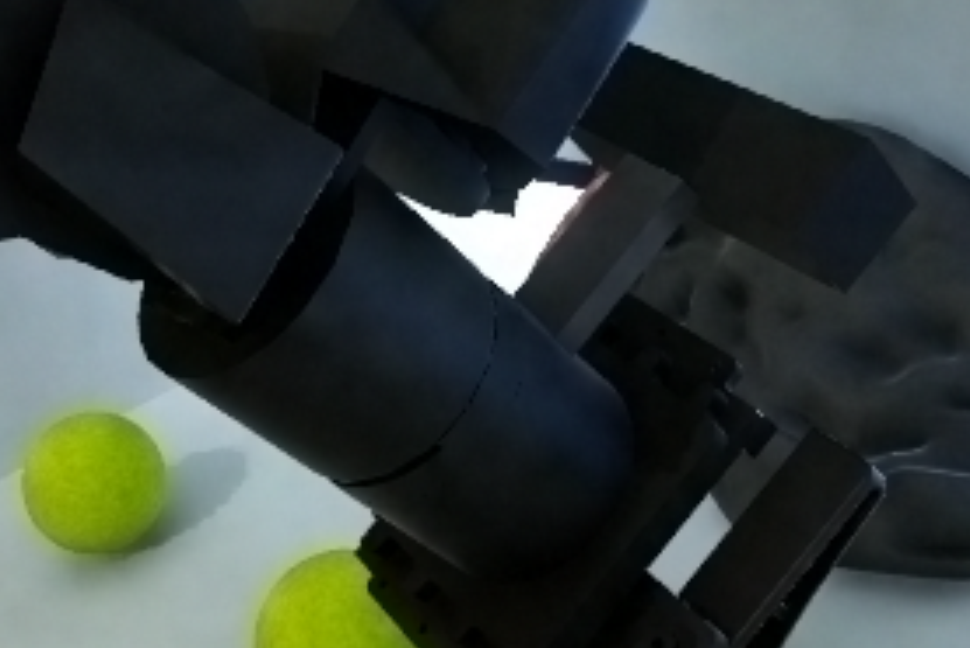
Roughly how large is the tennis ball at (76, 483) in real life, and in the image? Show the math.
True size ≈ 6.4 cm
Endpoints: (21, 483), (164, 483)
Apparent size = 164 - 21 = 143 px
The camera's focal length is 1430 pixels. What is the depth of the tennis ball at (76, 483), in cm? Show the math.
Distance = focal length * true size / apparent size = 1430 * 6.4 / 143 = 64.0 cm
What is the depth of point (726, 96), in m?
0.322
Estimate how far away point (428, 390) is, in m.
0.281
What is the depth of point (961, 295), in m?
0.559
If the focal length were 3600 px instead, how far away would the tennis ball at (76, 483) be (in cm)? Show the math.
Distance = focal length * true size / apparent size = 3600 * 6.4 / 143 = 161.1 cm
